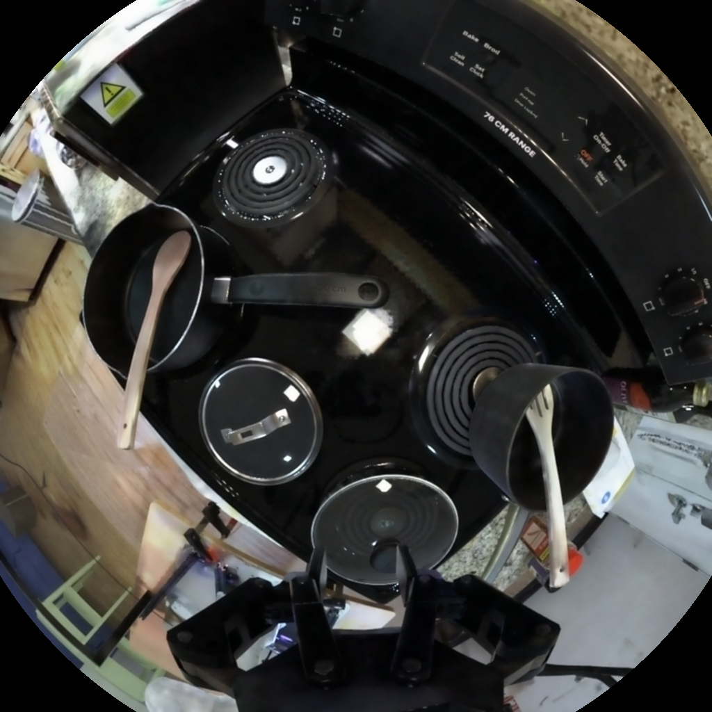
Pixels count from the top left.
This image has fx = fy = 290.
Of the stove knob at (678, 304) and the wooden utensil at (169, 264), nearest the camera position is the stove knob.
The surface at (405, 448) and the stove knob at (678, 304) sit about 14.7 inches from each other.
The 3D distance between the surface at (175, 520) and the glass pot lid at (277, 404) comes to 19.7 inches.
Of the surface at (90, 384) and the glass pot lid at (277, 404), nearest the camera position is the glass pot lid at (277, 404).
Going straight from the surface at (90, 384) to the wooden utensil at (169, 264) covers 67.5 inches.
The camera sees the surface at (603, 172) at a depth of 6.1 inches.
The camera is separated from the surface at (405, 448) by 14.6 inches.
